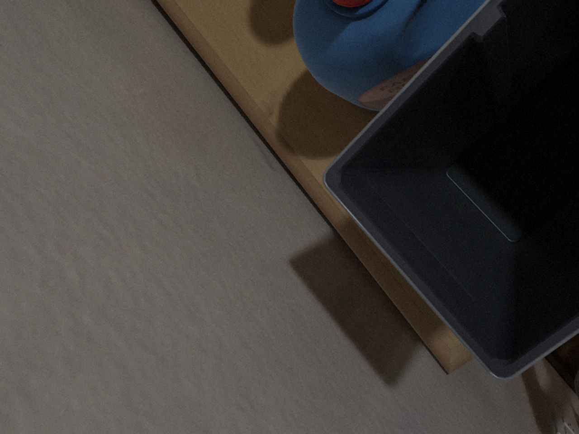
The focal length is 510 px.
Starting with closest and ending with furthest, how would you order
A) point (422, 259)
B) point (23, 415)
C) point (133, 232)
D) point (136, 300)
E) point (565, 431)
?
point (23, 415)
point (422, 259)
point (136, 300)
point (133, 232)
point (565, 431)

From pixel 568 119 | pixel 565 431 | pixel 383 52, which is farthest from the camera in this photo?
pixel 565 431

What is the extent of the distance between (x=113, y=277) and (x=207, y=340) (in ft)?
0.25

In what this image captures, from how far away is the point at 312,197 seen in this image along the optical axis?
0.67 meters

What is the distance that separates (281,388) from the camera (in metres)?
0.37

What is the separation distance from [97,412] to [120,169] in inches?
8.40

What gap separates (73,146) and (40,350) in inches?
7.22

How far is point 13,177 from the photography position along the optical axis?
0.31 m

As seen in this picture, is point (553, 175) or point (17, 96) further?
point (553, 175)

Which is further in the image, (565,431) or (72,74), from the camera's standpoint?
(565,431)

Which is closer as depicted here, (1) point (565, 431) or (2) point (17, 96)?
(2) point (17, 96)

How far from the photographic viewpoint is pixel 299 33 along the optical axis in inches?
16.71

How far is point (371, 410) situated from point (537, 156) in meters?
0.33

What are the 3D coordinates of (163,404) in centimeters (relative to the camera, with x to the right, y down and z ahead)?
(-7.0, 10.4, 28.0)

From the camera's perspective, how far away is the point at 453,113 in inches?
14.17

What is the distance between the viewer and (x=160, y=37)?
2.313 feet

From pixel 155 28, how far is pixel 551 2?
558 millimetres

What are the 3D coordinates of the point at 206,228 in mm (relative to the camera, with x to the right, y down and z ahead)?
(-73, 10, 444)

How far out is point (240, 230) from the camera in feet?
1.60

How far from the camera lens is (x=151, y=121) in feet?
1.66

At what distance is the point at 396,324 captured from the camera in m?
0.63

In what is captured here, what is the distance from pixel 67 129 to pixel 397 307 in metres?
0.44

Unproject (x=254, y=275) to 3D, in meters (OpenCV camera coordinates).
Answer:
(-0.031, 0.053, 0.450)
